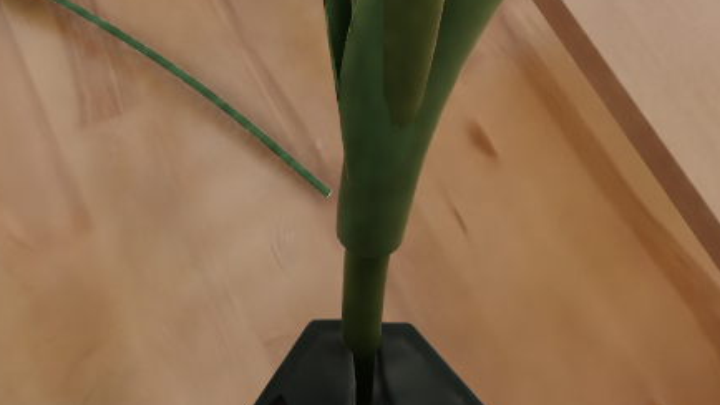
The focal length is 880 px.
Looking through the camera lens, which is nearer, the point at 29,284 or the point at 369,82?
the point at 369,82

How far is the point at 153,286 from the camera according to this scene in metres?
0.364

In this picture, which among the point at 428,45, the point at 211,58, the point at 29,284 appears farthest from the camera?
the point at 211,58

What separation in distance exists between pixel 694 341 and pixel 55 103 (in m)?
0.296

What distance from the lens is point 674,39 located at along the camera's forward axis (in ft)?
0.807

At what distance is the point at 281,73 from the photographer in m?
0.408

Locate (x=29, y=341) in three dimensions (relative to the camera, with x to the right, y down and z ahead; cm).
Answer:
(-13.5, 5.7, 35.3)

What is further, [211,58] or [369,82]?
[211,58]

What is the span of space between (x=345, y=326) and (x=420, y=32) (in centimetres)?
3.4

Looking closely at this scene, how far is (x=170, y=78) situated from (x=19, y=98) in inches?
2.75

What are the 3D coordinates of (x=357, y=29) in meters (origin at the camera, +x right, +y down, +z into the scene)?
(0.000, -0.011, 0.055)

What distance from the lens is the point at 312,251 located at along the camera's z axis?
14.68 inches

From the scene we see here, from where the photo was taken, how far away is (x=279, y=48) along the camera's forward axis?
1.356ft

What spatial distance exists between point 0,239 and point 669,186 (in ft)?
0.891

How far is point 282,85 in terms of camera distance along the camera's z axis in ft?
1.329

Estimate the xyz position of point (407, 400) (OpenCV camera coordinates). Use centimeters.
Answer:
(0.4, 1.7, 7.4)

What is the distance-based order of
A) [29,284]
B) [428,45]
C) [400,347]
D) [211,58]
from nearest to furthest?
[428,45], [400,347], [29,284], [211,58]

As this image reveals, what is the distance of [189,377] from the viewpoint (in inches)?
13.75

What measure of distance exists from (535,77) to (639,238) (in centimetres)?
8.8

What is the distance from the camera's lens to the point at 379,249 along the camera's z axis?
7.0 centimetres

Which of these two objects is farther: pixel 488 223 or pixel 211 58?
pixel 211 58

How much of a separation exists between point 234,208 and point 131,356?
0.250 ft

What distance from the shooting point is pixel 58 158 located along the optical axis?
1.267 feet
